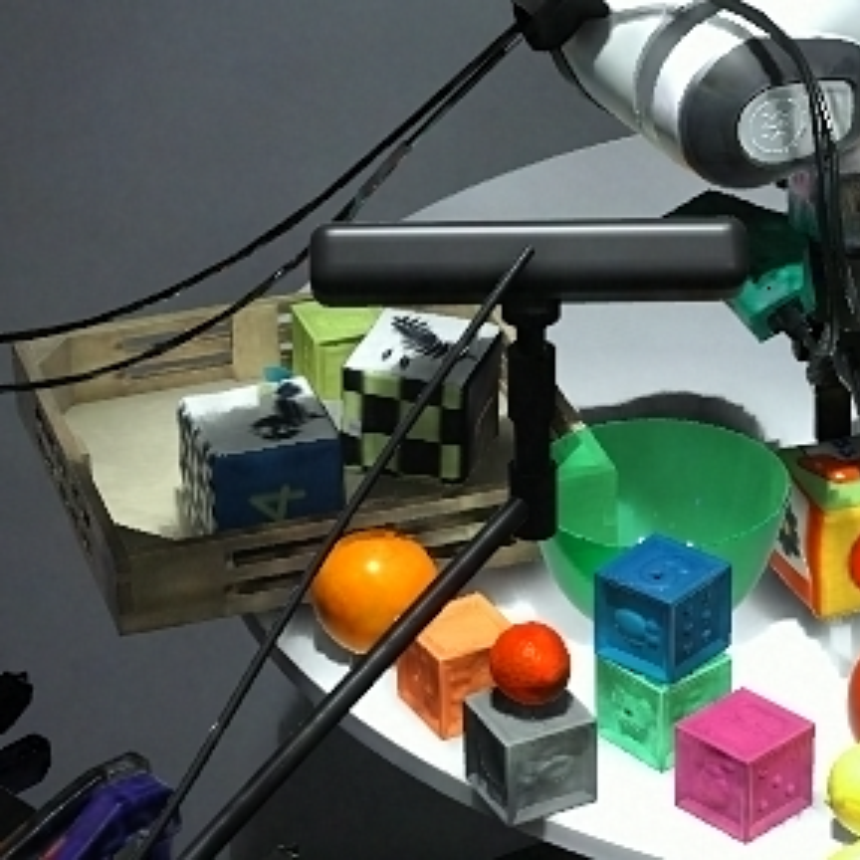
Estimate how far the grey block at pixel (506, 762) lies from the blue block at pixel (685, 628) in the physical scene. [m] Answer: Somewhere around 0.12 m.
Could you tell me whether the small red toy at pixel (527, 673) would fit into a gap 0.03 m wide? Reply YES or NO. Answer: NO
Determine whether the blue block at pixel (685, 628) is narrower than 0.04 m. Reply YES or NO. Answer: NO
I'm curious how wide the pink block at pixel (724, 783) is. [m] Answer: 0.07 m wide.
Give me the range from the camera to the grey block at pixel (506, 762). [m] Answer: Approximately 2.15 m.
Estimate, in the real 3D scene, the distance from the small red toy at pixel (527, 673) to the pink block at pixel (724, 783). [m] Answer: Close to 0.12 m.
